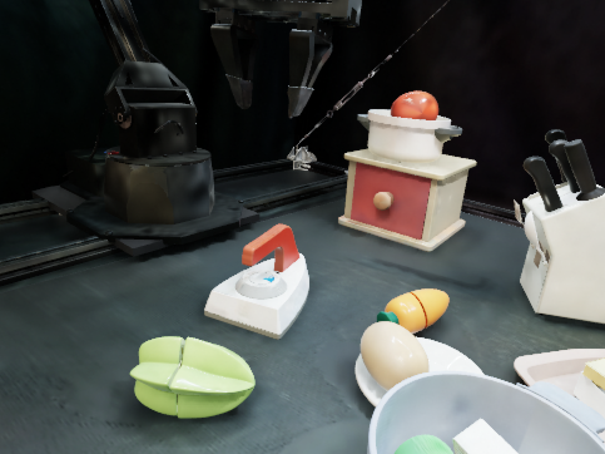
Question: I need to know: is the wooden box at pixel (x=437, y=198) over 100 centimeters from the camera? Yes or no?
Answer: no

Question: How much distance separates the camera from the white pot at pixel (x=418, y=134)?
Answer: Approximately 54 centimeters.

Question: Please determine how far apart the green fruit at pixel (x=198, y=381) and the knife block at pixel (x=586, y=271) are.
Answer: Just about 36 centimeters.

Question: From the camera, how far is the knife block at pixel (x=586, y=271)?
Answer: It's 39 centimeters away.

